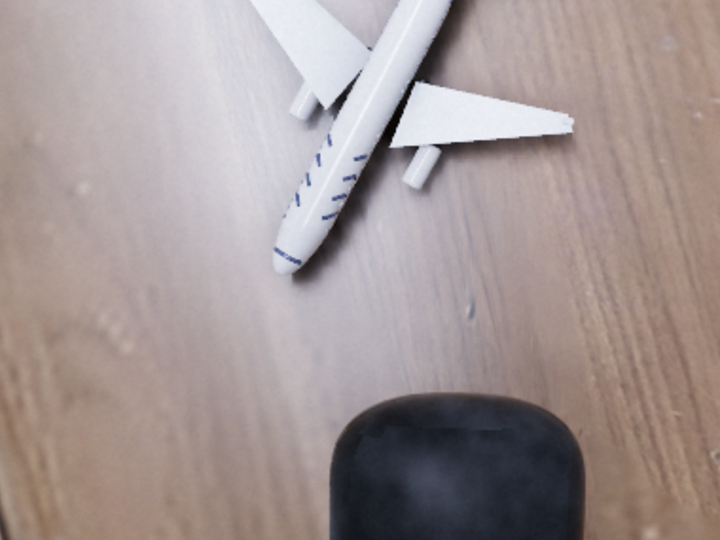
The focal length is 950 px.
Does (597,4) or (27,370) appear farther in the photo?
(27,370)

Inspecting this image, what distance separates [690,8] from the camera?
32.9 centimetres

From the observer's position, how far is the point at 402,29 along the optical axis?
312 mm

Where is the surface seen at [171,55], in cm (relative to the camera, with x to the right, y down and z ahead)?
(-6.5, -7.4, 34.5)

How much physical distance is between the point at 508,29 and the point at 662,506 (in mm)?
181

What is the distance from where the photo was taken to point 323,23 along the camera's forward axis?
32.7 cm

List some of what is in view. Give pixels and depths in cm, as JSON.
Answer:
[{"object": "white toy airplane", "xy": [408, 46], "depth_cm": 31.3}]

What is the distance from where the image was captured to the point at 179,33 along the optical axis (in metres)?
0.344

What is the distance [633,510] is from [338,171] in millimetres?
163

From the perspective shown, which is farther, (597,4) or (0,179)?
(0,179)

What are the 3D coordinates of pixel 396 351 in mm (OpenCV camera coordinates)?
(13, 30, 344)

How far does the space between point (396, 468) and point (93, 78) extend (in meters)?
0.250

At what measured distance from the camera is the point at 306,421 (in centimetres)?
34.8

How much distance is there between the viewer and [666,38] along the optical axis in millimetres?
330

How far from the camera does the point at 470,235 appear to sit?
1.113ft

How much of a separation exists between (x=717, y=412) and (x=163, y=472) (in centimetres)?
20.4

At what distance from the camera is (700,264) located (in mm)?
333
